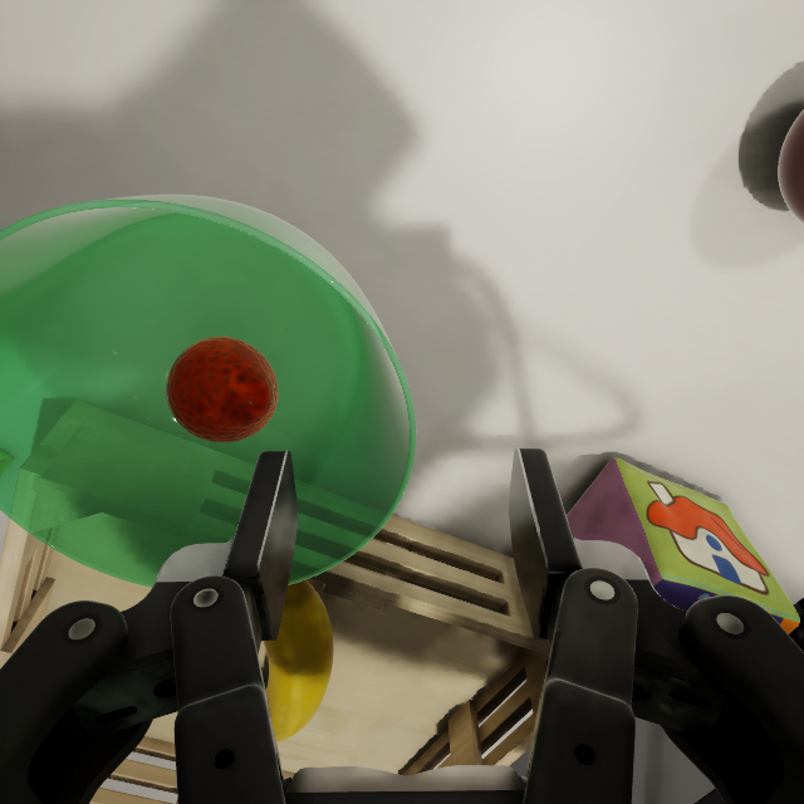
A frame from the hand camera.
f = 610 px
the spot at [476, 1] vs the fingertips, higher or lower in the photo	Higher
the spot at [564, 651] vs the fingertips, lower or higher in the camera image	Lower
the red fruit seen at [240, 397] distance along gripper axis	76 millimeters
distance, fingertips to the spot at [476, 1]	162 millimeters
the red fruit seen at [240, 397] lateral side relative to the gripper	Left
